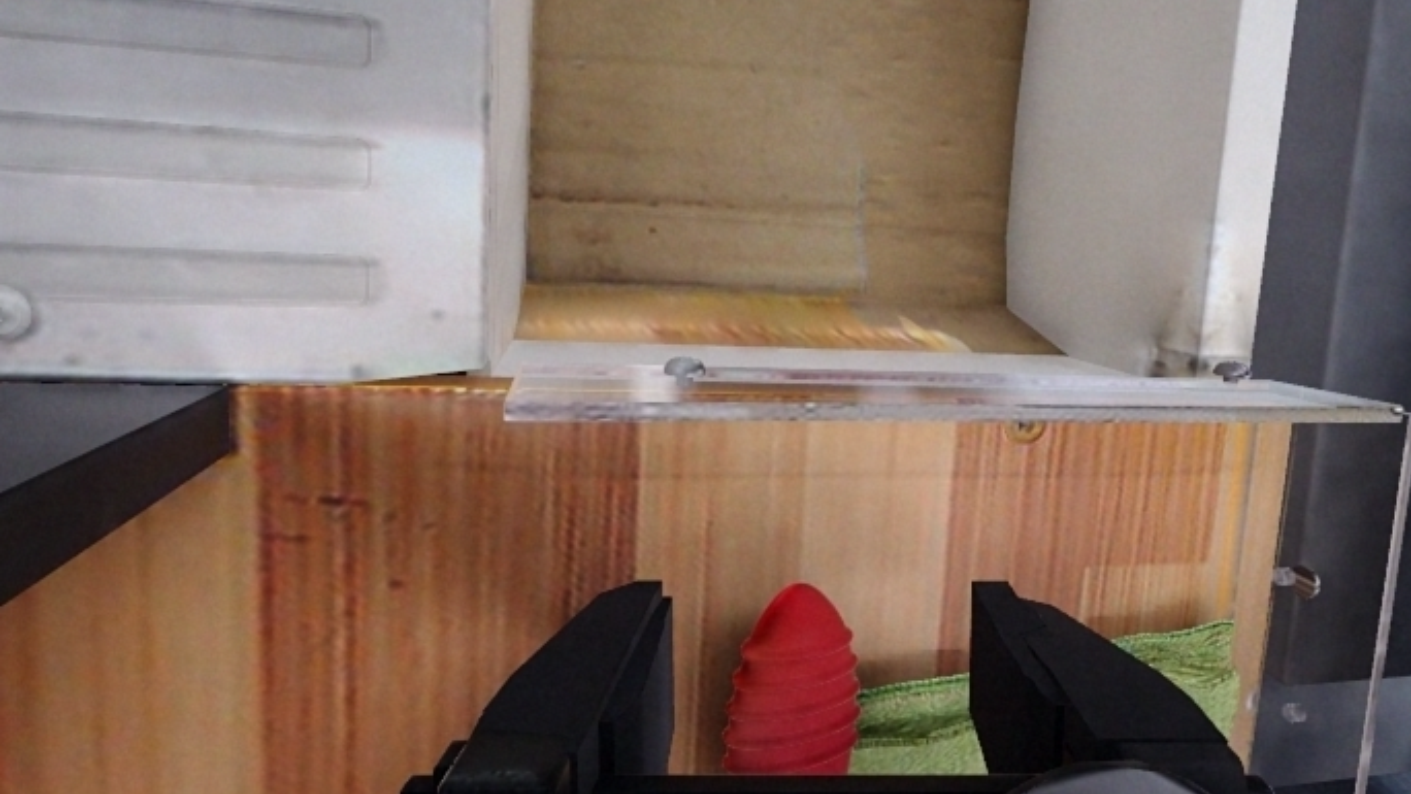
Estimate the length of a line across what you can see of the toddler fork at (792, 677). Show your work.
Actual span ~ 2.1 cm
Edge pixels: (732, 677), (856, 677)
Span in pixels = 856 - 732 = 124 px
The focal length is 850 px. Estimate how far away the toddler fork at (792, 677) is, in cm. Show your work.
Distance from the camera = focal length * actual span / span in pixels = 850 * 2.1 / 124 = 14.4 cm
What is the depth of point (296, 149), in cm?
12.9
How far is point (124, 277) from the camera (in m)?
0.126
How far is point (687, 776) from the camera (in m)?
0.099
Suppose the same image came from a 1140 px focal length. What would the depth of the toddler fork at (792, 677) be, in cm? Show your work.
Distance from the camera = focal length * actual span / span in pixels = 1140 * 2.1 / 124 = 19.3 cm
